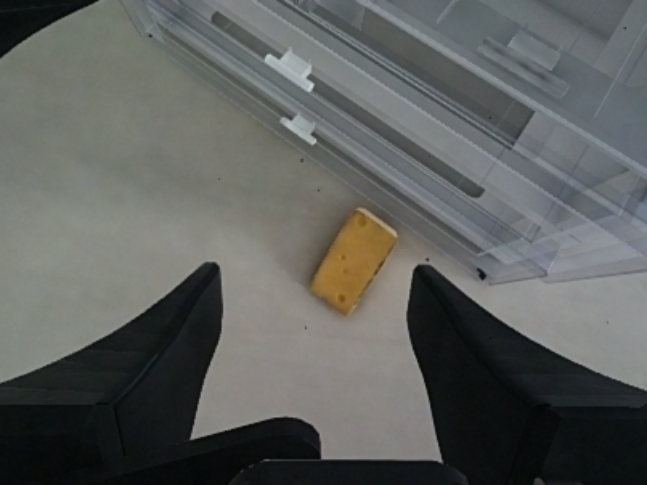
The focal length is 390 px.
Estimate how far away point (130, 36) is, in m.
0.330
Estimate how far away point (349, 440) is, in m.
0.244
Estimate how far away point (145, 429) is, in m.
0.067
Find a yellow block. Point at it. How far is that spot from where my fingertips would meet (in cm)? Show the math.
Where the fingertips would meet: at (316, 288), depth ≈ 12.7 cm
Yellow block: at (358, 244), depth ≈ 24.6 cm
Ahead = object depth - fingertip depth = 24.6 - 12.7 = 11.9 cm
Right of the fingertips ≈ 2.6 cm
Down from the fingertips ≈ 0.2 cm
Distance = √(ahead² + right² + down²) = √(11.9² + 2.6² + 0.2²) = 12.2 cm
